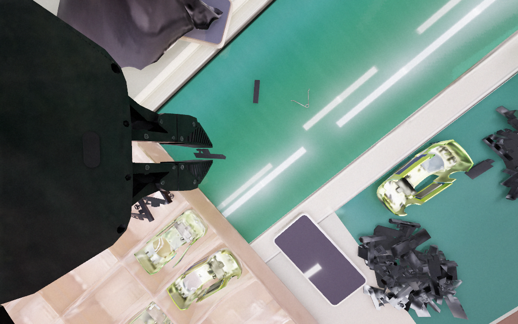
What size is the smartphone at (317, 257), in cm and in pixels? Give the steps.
Actual size ≈ 16.3 cm
Edge pixels: (286, 224), (352, 294)
Size in the image = √((352 - 286)² + (294 - 224)²) = 96 px
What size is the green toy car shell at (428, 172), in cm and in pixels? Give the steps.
Actual size ≈ 13.8 cm
Edge pixels: (385, 207), (461, 147)
Size in the image = √((461 - 385)² + (207 - 147)²) = 97 px
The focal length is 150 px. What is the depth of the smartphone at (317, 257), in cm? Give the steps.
Distance = focal length · actual size / size in the image = 150 · 16.3 / 96 = 25.5 cm
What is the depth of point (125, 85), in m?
0.067
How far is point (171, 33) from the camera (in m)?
0.228
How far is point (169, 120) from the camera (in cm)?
11.8
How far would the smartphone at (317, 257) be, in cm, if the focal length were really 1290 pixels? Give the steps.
Distance = focal length · actual size / size in the image = 1290 · 16.3 / 96 = 219.0 cm
